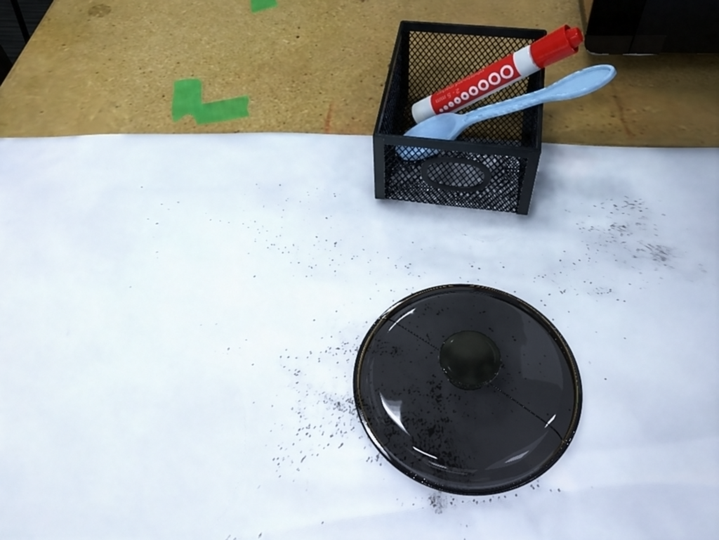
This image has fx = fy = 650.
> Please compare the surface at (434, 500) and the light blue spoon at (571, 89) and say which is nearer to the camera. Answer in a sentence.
Weighing the surface at (434, 500) against the light blue spoon at (571, 89) for camera distance, the nearer is the surface at (434, 500).
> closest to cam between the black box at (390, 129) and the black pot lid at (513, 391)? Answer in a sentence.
Between the black box at (390, 129) and the black pot lid at (513, 391), the one that comes first in depth is the black pot lid.
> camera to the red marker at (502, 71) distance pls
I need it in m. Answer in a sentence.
The red marker at (502, 71) appears at a camera distance of 0.412 m.
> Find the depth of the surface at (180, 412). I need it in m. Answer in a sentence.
The surface at (180, 412) has a depth from the camera of 0.363 m.
